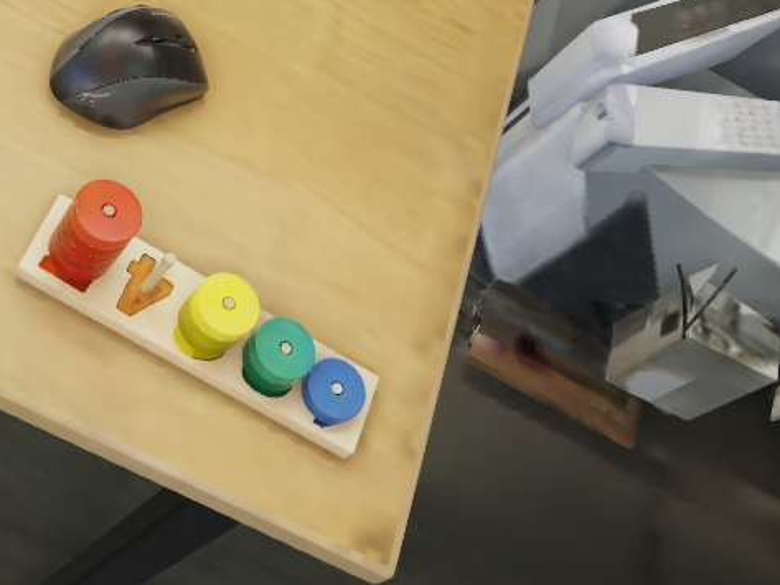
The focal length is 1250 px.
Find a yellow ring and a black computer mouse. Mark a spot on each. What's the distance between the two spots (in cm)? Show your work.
Yellow ring: at (218, 320), depth ≈ 68.0 cm
Black computer mouse: at (131, 51), depth ≈ 74.3 cm
Difference across the image ≈ 16.4 cm
Depth difference = 74.3 − 68.0 = 6.3 cm
Distance = √(difference across the image² + depth difference²) = √(16.4² + 6.3²) = 17.6 cm
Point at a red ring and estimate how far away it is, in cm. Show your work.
Position in the image: (122, 218)
Edge pixels: (80, 189), (130, 240)
Apparent size = √((130 − 80)² + (240 − 189)²) = 71 px
Physical size ≈ 3.7 cm
Depth = focal length × physical size / apparent size = 1250 × 3.7 / 71 = 65.1 cm
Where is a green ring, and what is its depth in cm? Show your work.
Position in the image: (276, 369)
Edge pixels: (258, 327), (306, 375)
Apparent size = √((306 − 258)² + (375 − 327)²) = 68 px
Physical size ≈ 3.8 cm
Depth = focal length × physical size / apparent size = 1250 × 3.8 / 68 = 69.9 cm
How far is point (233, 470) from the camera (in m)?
0.692
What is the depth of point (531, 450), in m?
1.727
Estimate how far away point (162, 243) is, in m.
0.737
